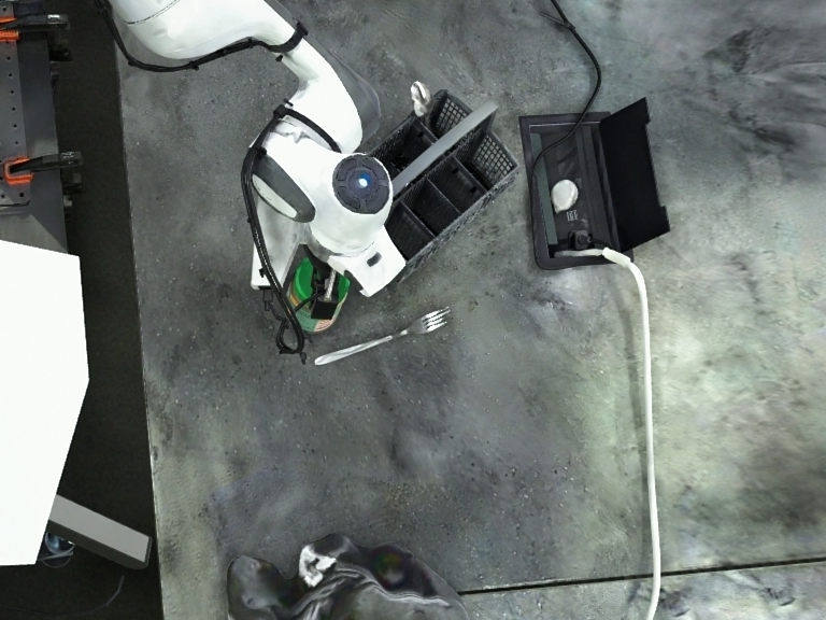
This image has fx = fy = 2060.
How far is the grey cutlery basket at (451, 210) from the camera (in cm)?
280.4
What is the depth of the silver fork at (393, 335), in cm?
281.4
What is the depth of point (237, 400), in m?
2.726
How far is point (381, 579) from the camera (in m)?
2.666
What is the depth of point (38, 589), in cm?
355.8
